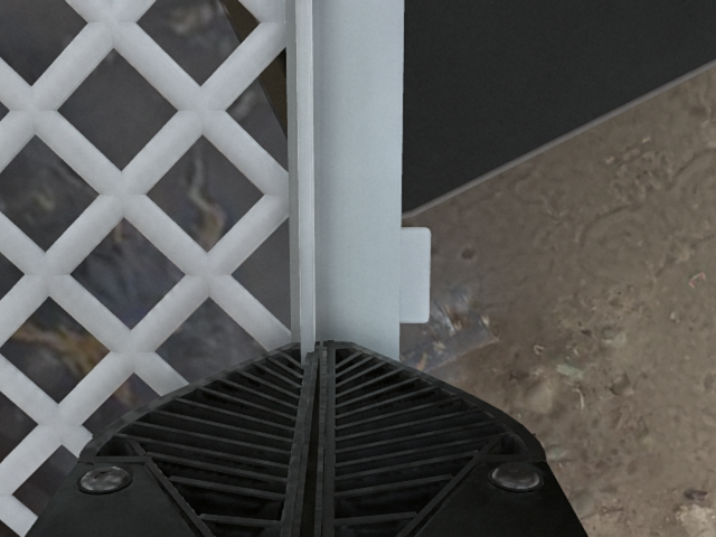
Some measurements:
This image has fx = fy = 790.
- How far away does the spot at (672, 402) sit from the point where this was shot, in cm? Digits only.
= 100.3
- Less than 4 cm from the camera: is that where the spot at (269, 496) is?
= no
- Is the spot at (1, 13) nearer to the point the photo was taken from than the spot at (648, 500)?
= yes
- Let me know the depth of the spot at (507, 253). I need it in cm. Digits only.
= 96.2
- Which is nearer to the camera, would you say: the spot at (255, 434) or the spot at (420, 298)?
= spot at (255, 434)
